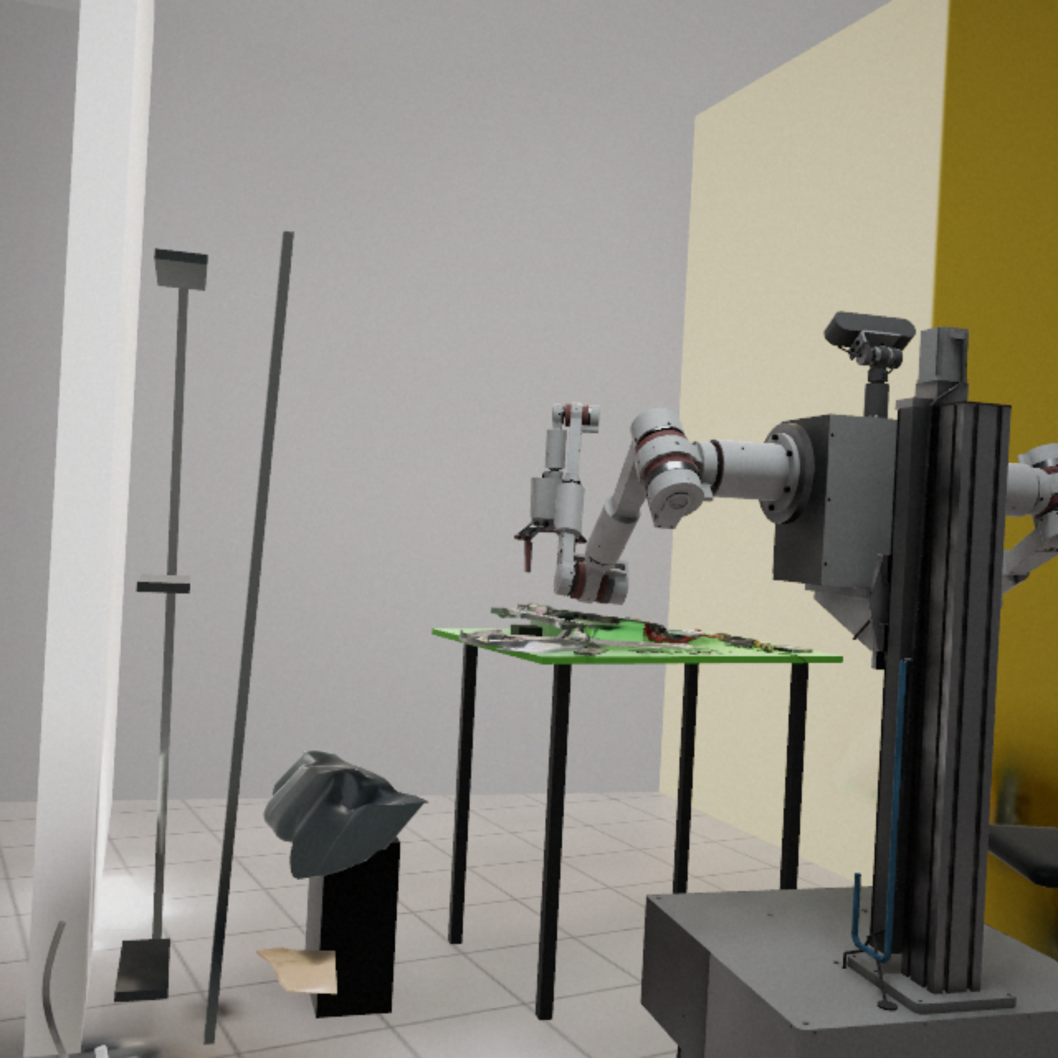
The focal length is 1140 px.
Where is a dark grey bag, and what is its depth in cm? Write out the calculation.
Location: (344, 800)
Opposite edges: (289, 860), (370, 772)
Span in the image = sqrt((370 - 289)**2 + (860 - 772)**2) = 120 px
Actual span ~ 25.7 cm
Depth = focal length * actual span / span in the image = 1140 * 25.7 / 120 = 244.2 cm
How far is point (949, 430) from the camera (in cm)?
166.3
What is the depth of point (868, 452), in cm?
182.5
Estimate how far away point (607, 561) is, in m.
2.046
